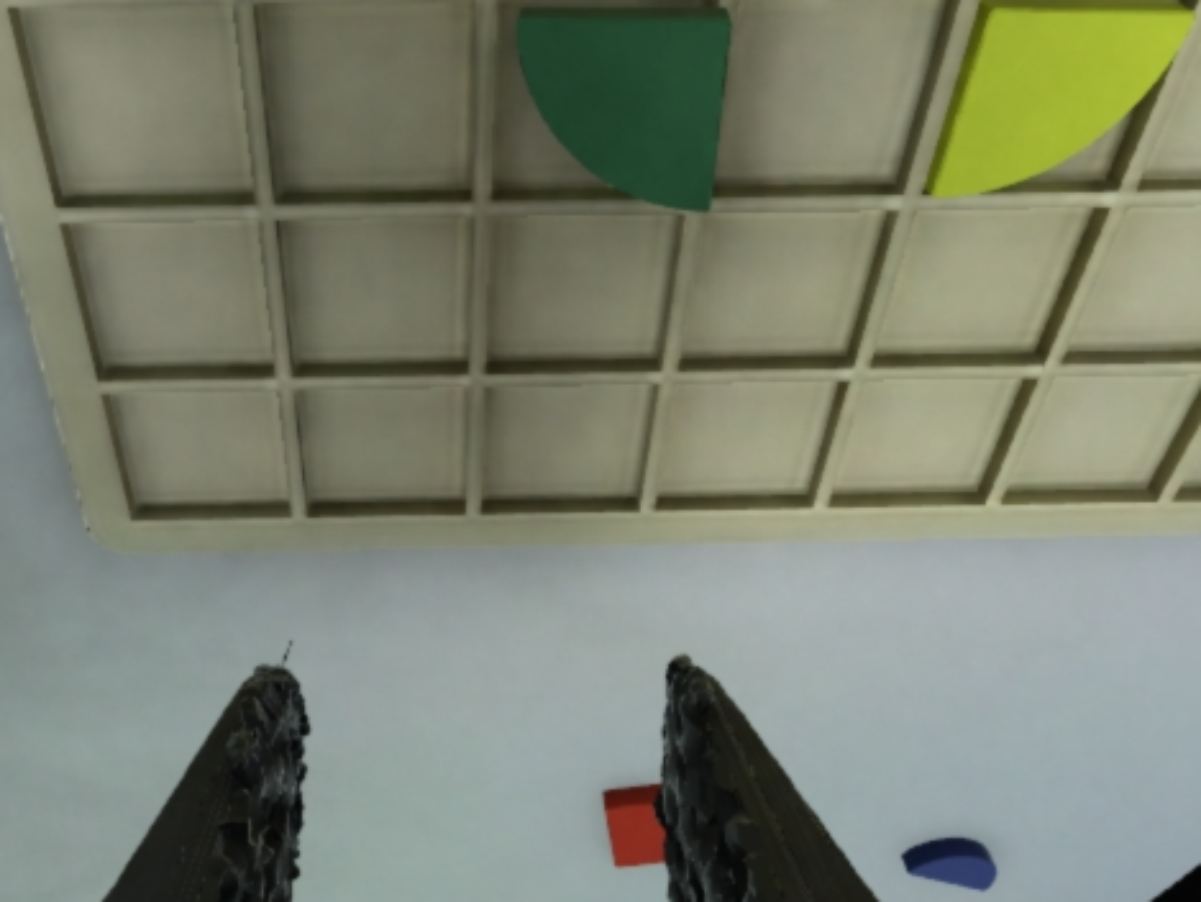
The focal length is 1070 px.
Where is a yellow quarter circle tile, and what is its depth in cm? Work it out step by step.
Location: (1012, 124)
Opposite edges: (1058, 163), (1062, 0)
Apparent size = √((1062 − 1058)² + (163 − 0)²) = 163 px
Real size ≈ 2.2 cm
Depth = focal length × real size ÷ apparent size = 1070 × 2.2 ÷ 163 = 14.4 cm
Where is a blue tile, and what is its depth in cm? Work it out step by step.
Location: (935, 864)
Opposite edges: (909, 850), (995, 869)
Apparent size = √((995 − 909)² + (869 − 850)²) = 88 px
Real size ≈ 2.0 cm
Depth = focal length × real size ÷ apparent size = 1070 × 2.0 ÷ 88 = 24.3 cm
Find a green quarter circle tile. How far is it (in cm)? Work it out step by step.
Location: (646, 108)
Opposite edges: (538, 110), (722, 110)
Apparent size = 722 − 538 = 184 px
Real size ≈ 2.3 cm
Depth = focal length × real size ÷ apparent size = 1070 × 2.3 ÷ 184 = 13.4 cm
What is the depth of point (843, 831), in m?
0.256
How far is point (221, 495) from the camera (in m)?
0.184
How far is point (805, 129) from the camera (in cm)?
14.5
